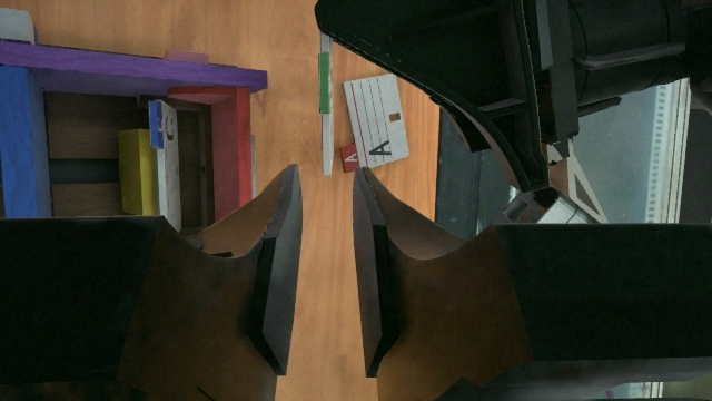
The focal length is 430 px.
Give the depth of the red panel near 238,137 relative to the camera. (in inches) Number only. 9.8
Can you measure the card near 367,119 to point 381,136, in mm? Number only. 22
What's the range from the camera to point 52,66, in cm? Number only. 19.9
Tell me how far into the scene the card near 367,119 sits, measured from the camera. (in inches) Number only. 16.4
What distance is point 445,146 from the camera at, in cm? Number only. 48.3
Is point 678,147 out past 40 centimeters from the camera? Yes.
